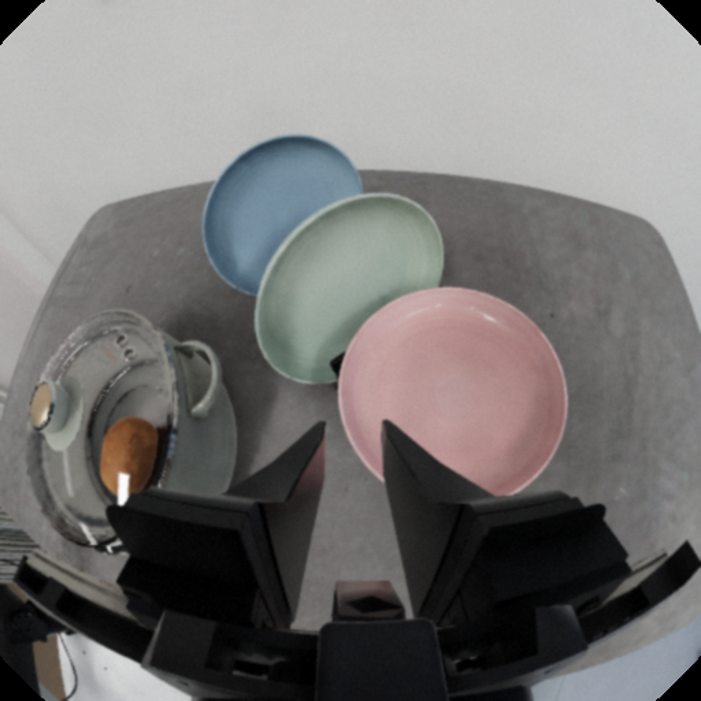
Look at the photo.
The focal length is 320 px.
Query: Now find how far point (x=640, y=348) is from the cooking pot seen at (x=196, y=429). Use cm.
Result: About 57.2 cm
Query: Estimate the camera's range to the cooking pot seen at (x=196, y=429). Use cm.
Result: About 24.7 cm
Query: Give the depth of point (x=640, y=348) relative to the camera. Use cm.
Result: About 33.8 cm
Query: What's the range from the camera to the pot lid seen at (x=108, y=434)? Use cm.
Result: About 19.7 cm
